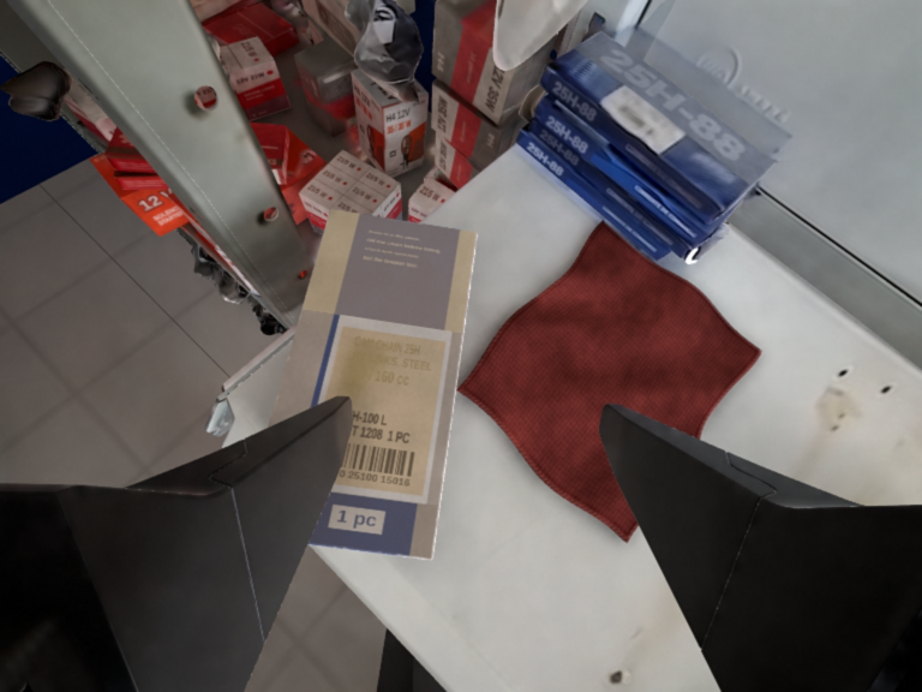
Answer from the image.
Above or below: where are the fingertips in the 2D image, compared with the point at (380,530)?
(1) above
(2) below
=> (1) above
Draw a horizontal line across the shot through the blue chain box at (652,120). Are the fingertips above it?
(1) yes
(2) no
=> (2) no
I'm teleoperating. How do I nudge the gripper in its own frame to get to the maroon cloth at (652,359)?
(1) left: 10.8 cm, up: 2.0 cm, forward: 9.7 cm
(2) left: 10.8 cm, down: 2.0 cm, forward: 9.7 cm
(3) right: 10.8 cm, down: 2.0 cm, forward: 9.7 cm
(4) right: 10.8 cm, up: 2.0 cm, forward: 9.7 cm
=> (3) right: 10.8 cm, down: 2.0 cm, forward: 9.7 cm
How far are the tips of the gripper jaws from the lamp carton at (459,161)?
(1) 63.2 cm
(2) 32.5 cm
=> (2) 32.5 cm
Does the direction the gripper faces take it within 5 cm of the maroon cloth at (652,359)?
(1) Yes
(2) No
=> (2) No
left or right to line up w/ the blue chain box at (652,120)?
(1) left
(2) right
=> (2) right
